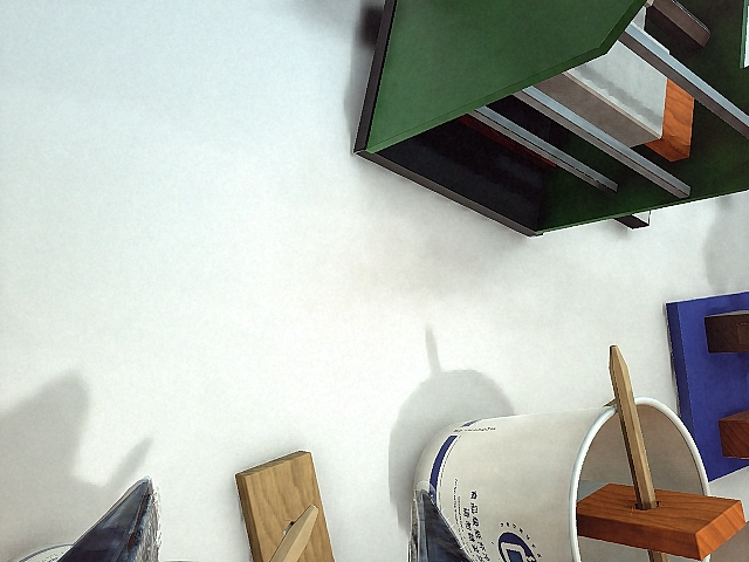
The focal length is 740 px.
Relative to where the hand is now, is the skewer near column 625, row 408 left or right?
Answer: right
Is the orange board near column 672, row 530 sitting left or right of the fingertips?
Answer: right
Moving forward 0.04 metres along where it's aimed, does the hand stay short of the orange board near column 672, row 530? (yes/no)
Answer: yes
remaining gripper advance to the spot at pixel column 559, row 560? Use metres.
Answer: 0.076 metres
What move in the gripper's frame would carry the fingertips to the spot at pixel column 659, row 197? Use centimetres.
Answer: right: 12.4 centimetres, then down: 2.3 centimetres, then forward: 18.2 centimetres
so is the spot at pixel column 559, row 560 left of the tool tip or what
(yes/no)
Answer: no
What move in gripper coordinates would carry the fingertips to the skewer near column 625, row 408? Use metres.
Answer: right: 0.091 metres, then down: 0.059 metres, then forward: 0.101 metres
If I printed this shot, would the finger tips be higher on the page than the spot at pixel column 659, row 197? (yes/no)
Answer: no
